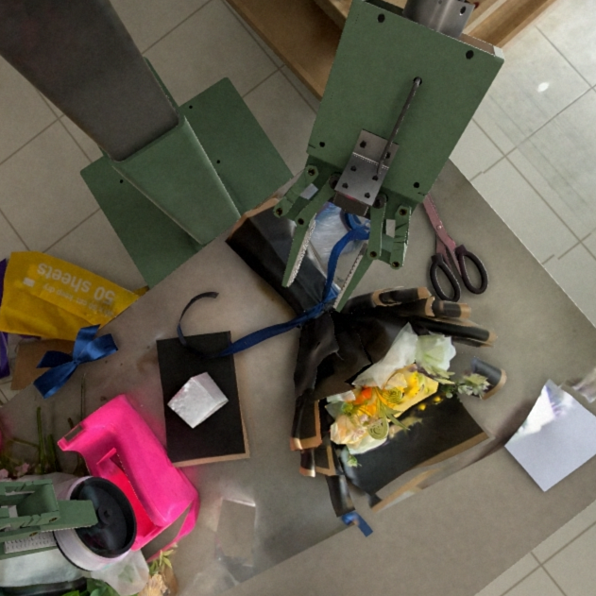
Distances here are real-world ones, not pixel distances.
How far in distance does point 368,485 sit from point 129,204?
3.475ft

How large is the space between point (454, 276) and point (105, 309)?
1178 mm

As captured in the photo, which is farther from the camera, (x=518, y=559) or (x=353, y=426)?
(x=518, y=559)

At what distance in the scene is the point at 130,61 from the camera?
0.507 metres

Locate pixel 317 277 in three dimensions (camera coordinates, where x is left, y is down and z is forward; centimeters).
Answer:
(-2.6, -2.7, 53.2)

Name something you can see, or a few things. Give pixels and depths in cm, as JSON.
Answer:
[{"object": "white block", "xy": [192, 399], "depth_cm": 52.5}, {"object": "scissors", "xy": [444, 239], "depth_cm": 58.2}, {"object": "bouquet", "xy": [384, 429], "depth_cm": 47.2}, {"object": "pink tape dispenser", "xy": [121, 453], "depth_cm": 50.6}, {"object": "white sheet", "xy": [554, 455], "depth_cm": 54.1}]

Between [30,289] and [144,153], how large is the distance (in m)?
1.024

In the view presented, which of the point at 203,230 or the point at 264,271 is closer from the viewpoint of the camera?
the point at 264,271

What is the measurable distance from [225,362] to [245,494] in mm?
189

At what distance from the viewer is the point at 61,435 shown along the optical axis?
0.577 metres

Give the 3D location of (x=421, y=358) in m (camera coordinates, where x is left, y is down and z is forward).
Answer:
(-0.148, 0.073, 0.484)

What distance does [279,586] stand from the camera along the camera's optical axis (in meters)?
0.546

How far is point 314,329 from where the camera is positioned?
51.9 cm

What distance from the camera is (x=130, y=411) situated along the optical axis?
563mm

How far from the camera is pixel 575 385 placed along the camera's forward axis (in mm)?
562

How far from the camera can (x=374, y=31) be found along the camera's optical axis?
9.43 inches

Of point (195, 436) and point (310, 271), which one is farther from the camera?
point (195, 436)

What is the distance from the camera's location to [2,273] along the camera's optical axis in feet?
4.928
